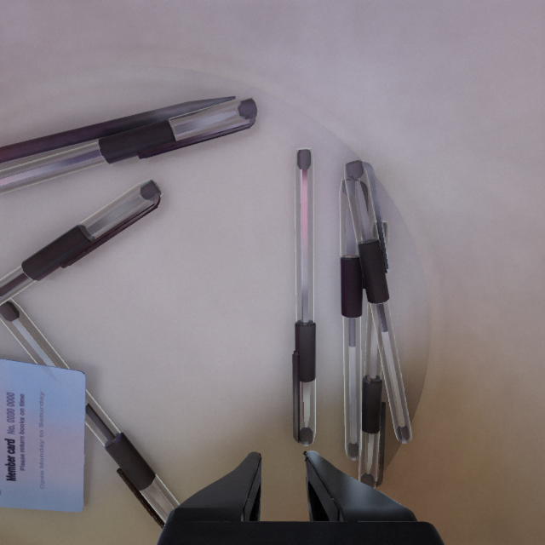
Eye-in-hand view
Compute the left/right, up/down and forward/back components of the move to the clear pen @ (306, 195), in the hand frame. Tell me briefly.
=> Shift 0.4 in right, 4.7 in up and 0.6 in forward.
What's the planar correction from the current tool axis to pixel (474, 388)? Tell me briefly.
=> Just 3.6 in right and 1.2 in up.
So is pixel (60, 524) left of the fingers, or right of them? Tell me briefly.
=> It's left for pixel (60, 524).
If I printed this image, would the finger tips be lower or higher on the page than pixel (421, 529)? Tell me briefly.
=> The finger tips are higher in the image.
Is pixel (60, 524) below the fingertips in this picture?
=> Yes.
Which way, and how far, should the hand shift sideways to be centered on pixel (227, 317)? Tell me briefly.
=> Approximately 1.1 in left.
